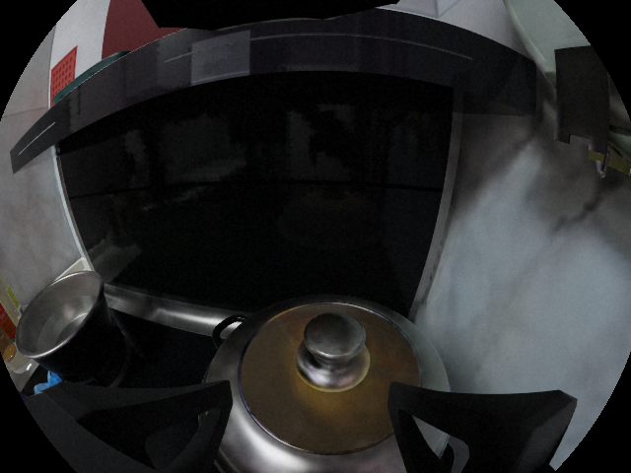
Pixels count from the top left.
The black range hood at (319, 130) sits twenty-nine centimetres from the gripper's fingertips.
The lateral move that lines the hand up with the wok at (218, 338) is thirteen centimetres left.
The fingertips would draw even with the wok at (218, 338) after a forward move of nineteen centimetres.
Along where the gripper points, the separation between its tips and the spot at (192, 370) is twenty-seven centimetres.
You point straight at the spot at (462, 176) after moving twenty-two centimetres right and eighteen centimetres up.
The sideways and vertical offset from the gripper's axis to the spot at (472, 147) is twenty-two centimetres right and twenty-one centimetres up.
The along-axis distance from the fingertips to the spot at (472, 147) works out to fifteen centimetres.
